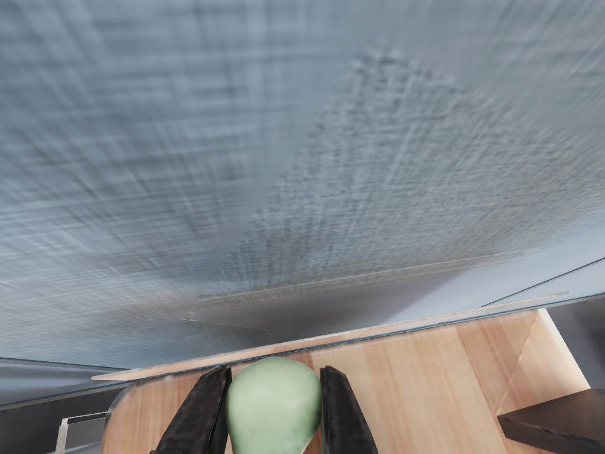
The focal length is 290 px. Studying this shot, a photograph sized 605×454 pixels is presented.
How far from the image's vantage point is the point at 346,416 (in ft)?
0.330

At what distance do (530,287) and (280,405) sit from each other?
43.3 cm

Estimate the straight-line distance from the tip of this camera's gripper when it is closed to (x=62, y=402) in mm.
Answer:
718

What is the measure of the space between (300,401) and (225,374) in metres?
0.035

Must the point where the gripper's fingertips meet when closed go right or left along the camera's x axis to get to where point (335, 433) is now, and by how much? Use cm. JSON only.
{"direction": "right", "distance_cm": 2.2}

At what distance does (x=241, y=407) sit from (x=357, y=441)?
0.042 meters

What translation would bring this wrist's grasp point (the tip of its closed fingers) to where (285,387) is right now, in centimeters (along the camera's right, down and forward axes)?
(0.5, -1.1, -2.1)

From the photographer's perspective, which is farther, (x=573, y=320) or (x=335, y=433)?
(x=573, y=320)

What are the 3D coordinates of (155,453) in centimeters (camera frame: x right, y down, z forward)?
(-4.5, 6.9, 8.7)

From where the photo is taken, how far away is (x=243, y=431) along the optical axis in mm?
102

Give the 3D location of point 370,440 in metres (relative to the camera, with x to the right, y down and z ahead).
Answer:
(0.022, 0.069, 0.092)

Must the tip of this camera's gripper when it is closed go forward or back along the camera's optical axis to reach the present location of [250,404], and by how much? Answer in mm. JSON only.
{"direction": "back", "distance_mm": 24}

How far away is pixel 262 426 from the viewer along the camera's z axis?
0.330 feet

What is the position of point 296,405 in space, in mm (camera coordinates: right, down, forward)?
(-2, 64, 103)

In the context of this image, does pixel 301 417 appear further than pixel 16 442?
No

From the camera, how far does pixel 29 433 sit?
1.821ft

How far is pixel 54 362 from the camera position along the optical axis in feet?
0.914

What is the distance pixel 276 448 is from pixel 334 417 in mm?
23

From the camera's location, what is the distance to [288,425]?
0.101 metres

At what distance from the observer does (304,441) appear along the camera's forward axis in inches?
4.11

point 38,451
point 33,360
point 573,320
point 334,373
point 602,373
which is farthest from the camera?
point 573,320

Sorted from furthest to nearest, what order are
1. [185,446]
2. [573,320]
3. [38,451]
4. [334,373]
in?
1. [573,320]
2. [38,451]
3. [334,373]
4. [185,446]

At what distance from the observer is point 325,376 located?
120mm

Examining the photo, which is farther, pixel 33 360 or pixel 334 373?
pixel 33 360

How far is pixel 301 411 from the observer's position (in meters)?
0.103

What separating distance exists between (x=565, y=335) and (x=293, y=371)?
2.909 feet
